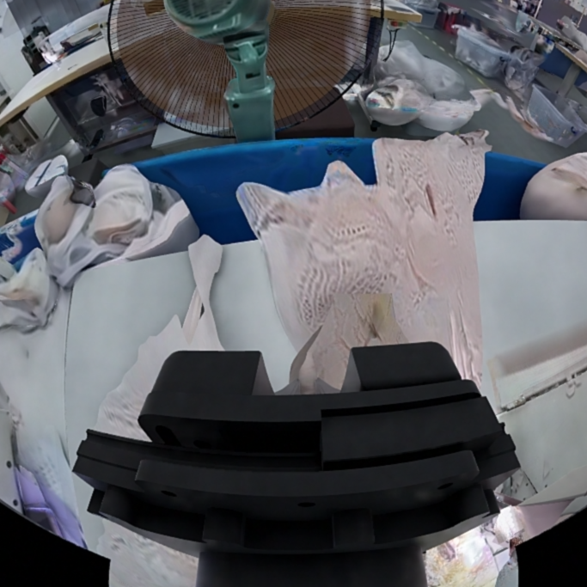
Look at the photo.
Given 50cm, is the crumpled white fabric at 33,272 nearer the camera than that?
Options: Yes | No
Yes
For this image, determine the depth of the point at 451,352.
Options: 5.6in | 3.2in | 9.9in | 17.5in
9.9in
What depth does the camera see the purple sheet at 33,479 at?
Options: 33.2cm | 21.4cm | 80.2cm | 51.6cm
21.4cm
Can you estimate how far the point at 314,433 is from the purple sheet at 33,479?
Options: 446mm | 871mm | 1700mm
446mm
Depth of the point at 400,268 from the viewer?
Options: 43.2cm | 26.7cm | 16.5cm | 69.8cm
26.7cm
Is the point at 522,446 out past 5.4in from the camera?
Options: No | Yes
Yes
